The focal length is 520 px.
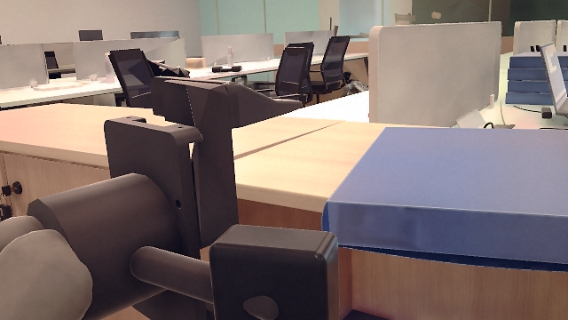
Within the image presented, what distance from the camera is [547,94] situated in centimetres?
194.9

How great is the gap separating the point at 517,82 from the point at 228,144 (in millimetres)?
2020

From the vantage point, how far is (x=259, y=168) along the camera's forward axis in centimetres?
65.6

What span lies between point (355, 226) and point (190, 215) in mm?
202

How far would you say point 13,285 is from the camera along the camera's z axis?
0.592 feet

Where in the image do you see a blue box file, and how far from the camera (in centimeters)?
(521,59), 198.7 centimeters

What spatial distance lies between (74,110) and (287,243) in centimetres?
123.0

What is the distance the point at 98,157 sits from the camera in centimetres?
75.4

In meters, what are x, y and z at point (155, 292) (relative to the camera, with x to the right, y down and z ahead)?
(-0.057, 0.059, 0.230)

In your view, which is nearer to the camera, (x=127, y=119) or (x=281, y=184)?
(x=127, y=119)

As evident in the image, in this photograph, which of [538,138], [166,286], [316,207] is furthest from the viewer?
[538,138]

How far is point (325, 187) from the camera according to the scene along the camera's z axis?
0.56 metres

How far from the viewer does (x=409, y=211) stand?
381 millimetres

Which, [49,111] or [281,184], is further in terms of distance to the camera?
[49,111]

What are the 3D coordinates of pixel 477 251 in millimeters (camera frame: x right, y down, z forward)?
(139, 65, 372)

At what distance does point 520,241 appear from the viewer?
36.1 cm

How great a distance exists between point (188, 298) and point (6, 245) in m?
0.08

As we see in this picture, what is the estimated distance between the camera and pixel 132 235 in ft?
0.69
